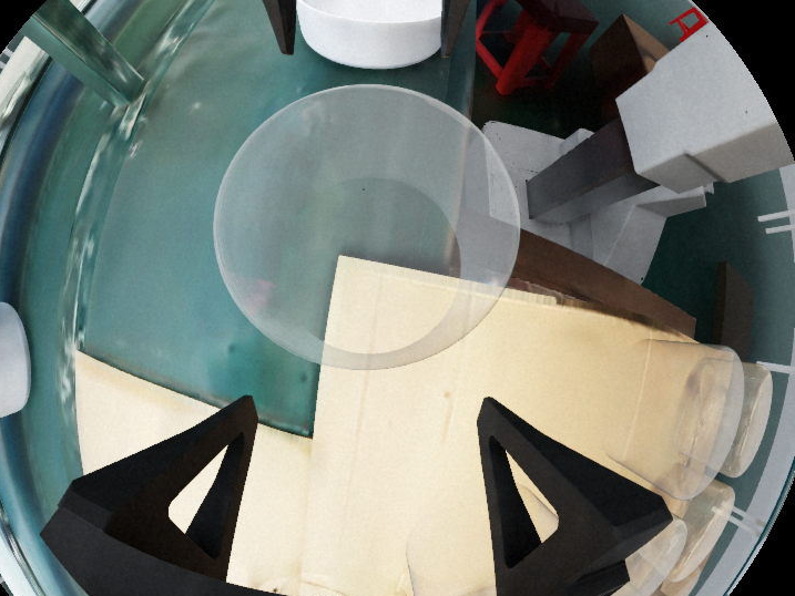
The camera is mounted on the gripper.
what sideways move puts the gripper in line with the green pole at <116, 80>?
Left 11.9 inches.

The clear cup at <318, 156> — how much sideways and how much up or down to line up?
Left 1.0 inches; up 3.5 inches.

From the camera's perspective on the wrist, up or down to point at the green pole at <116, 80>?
Up.

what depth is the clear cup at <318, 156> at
Around 5.3 inches.

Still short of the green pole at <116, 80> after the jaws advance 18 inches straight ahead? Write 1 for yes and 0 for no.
0

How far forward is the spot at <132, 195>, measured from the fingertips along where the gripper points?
Around 7.8 inches.

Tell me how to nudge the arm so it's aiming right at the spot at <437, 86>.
Right 2.6 inches; up 7.0 inches.

